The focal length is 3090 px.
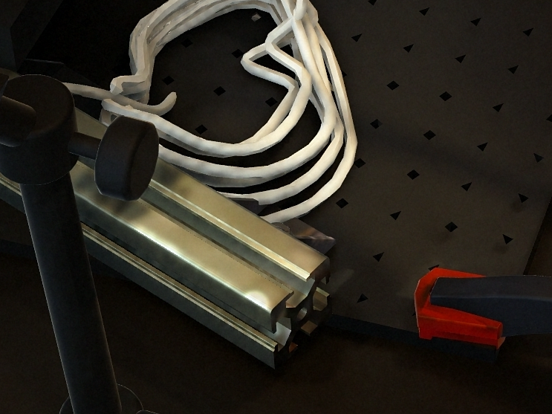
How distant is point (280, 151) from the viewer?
1399mm

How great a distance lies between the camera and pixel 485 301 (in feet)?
4.28

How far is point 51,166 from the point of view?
1.10 m

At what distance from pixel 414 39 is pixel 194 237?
18.6 cm

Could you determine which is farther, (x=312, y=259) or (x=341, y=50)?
(x=341, y=50)

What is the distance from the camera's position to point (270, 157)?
1397 millimetres

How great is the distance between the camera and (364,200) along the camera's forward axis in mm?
1377

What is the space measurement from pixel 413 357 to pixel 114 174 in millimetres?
276

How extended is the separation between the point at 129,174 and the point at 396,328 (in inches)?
10.57

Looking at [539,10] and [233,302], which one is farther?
[539,10]

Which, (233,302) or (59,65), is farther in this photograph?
(59,65)

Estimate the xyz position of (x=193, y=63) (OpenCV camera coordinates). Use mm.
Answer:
(-38, -67, 1440)

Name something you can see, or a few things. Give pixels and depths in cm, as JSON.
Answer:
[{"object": "coiled white cable", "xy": [179, 15], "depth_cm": 144.5}]

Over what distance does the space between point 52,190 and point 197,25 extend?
349 millimetres

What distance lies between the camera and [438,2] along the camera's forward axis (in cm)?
145.9

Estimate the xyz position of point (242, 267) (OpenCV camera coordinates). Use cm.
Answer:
(-1.4, 2.5, 130.2)

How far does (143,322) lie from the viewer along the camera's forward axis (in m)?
1.35

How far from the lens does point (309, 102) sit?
141.9 centimetres
